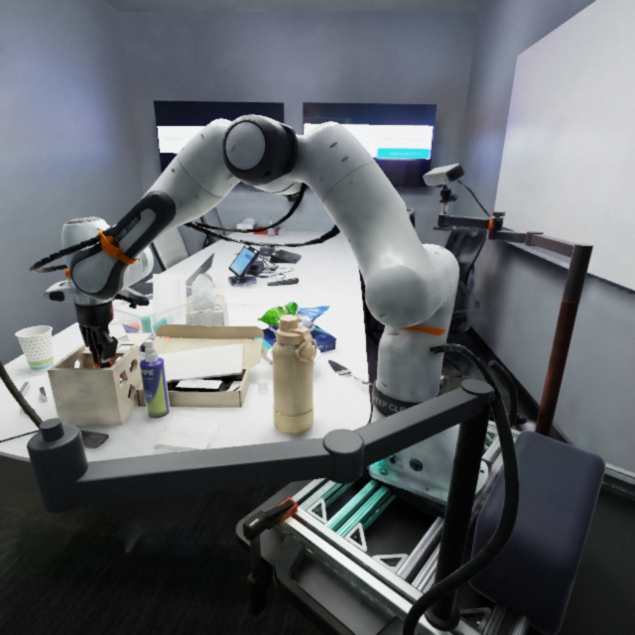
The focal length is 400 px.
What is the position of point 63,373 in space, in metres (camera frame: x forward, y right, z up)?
(0.870, -0.554, -0.122)

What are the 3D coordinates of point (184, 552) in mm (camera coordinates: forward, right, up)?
(1481, -496, -873)

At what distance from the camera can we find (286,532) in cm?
62.2

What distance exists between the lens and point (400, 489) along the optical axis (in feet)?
2.196

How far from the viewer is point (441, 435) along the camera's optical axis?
25.98 inches

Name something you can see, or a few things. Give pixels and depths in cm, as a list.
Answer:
- tan water bottle (300,419): 88.0 cm
- white folded napkin (179,431): 89.0 cm
- open brown cardboard box (235,333): 118.2 cm
- patterned paper cup (35,349): 113.3 cm
- black cord (511,506): 34.6 cm

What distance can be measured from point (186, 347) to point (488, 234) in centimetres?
85.6

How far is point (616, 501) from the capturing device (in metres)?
0.709

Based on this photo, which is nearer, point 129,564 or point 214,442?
point 214,442

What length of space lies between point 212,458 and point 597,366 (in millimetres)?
2026

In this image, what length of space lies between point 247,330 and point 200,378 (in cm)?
20.2

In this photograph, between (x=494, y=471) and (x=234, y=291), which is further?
(x=234, y=291)

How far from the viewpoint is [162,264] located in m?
2.462

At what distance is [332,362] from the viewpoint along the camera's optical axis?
1.235 meters

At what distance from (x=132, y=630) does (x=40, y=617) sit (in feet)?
1.010

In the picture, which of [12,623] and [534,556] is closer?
[534,556]

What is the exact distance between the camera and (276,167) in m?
0.614

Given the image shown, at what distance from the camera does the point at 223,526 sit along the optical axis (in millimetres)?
1593
